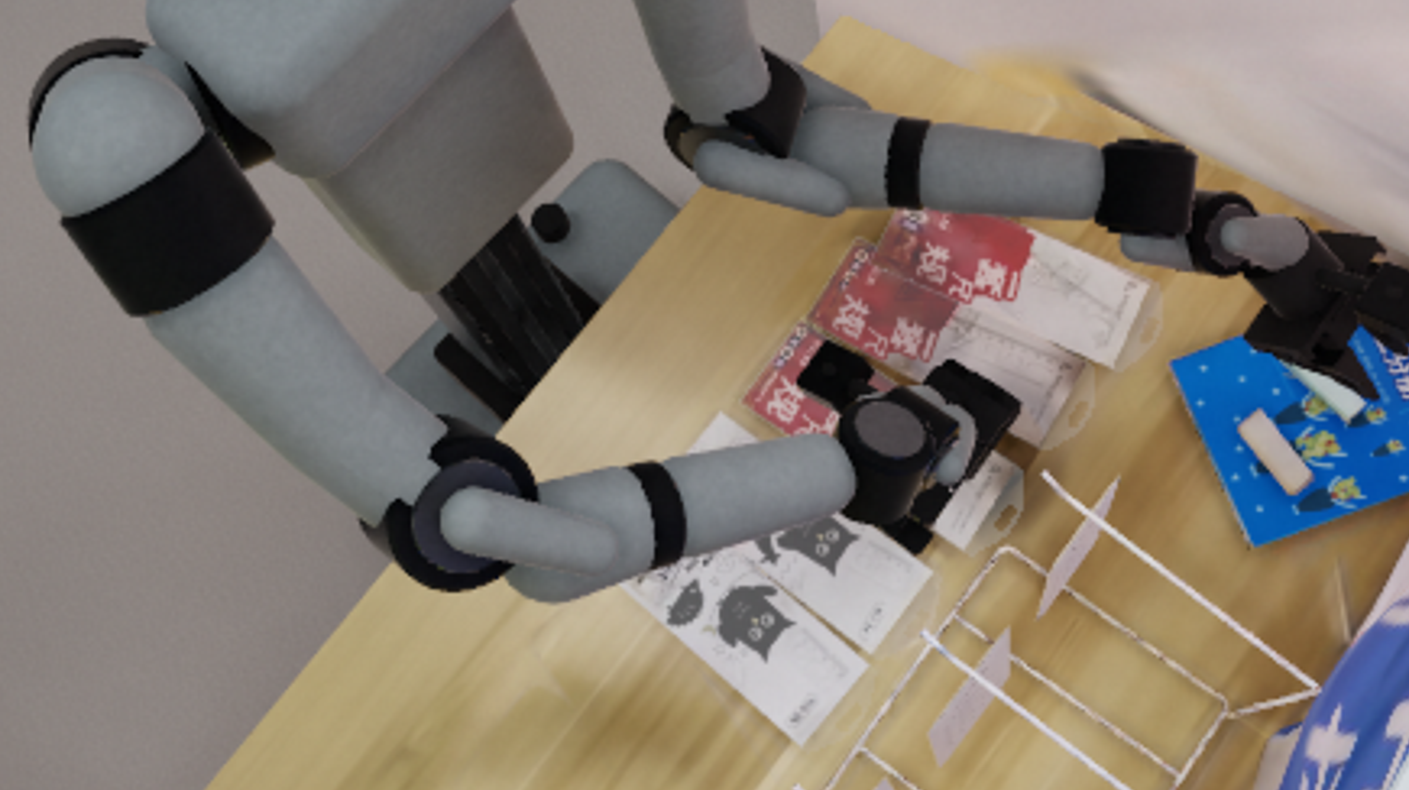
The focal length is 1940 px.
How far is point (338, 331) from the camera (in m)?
1.02
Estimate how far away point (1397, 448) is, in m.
1.48
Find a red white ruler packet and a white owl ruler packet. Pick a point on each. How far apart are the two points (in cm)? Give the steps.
Red white ruler packet: at (934, 247), depth ≈ 157.2 cm
White owl ruler packet: at (723, 584), depth ≈ 148.6 cm
Gap in the image plane ≈ 30.6 cm
Depth gap = 157.2 - 148.6 = 8.6 cm
Straight-line distance = sqrt(gap in the image plane^2 + depth gap^2) = sqrt(30.6^2 + 8.6^2) = 31.8 cm
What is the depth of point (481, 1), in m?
1.14
